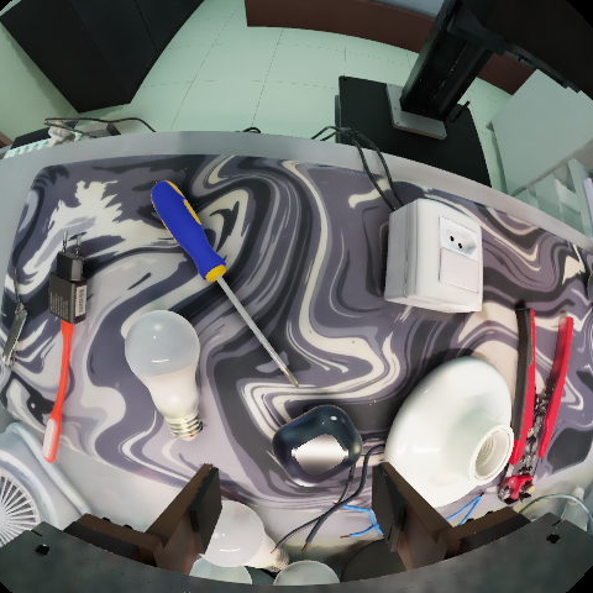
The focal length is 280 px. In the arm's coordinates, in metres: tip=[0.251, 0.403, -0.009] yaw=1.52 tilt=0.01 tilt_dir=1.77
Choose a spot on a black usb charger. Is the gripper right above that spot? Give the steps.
Black usb charger: at (69, 311)
Going straight down, the gripper lands at: (293, 443)
Offset right in the picture ~ -0.183 m
Offset up in the picture ~ 0.086 m
Picture right, in the arm's axes = (cos(yaw), sin(yaw)) = (cos(1.52), sin(1.52)) = (0.051, 0.999)
Picture up, in the arm's axes = (-sin(yaw), cos(yaw)) = (-0.999, 0.051)
Move = offset right * picture right + offset up * picture up = -0.183 * (0.051, 0.999) + 0.086 * (-0.999, 0.051) = (-0.095, -0.178) m
Target = tip + move = (0.251, 0.403) + (-0.095, -0.178) = (0.156, 0.225) m
Length of the move = sqrt((-0.095)**2 + (-0.178)**2) = 0.202 m
Lined up (within 0.02 m)? 0.202 >= 0.02, so no
